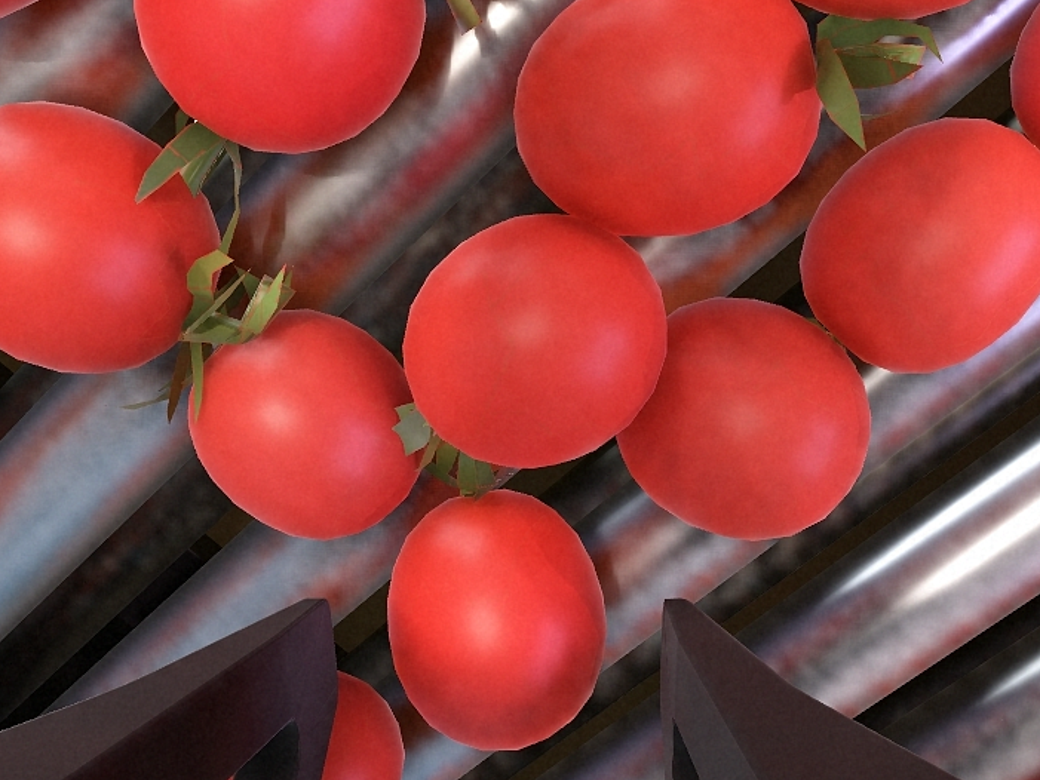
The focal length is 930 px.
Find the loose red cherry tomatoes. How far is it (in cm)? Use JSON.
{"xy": [525, 307], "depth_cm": 8.7}
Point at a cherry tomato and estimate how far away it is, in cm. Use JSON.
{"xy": [534, 610], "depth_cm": 10.5}
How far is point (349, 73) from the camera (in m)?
0.087
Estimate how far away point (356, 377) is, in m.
0.101
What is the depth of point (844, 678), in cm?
13.1
